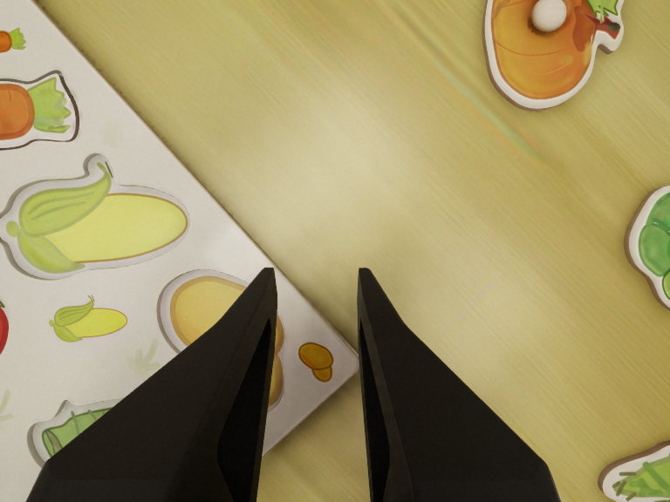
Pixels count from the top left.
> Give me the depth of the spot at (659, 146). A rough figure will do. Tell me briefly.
Maybe 0.19 m.
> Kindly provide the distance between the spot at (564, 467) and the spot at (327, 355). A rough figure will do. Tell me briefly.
Best guess: 0.12 m.
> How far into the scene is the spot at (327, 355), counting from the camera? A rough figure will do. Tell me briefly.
Looks like 0.19 m.
